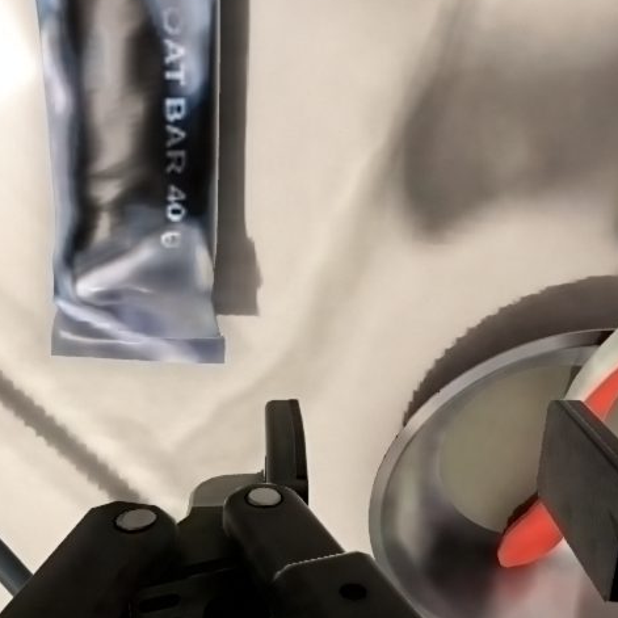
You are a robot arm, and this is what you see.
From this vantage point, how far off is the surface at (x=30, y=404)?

Approx. 0.274 m

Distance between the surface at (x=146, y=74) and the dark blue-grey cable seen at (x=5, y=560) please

Approx. 0.147 m

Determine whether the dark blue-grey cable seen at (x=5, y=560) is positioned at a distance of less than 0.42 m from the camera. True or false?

True

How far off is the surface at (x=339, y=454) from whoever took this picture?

Approx. 0.289 m

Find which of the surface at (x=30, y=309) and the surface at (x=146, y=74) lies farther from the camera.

The surface at (x=30, y=309)

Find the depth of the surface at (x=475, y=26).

Approx. 0.229 m

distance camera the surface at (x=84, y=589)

Approx. 0.096 m

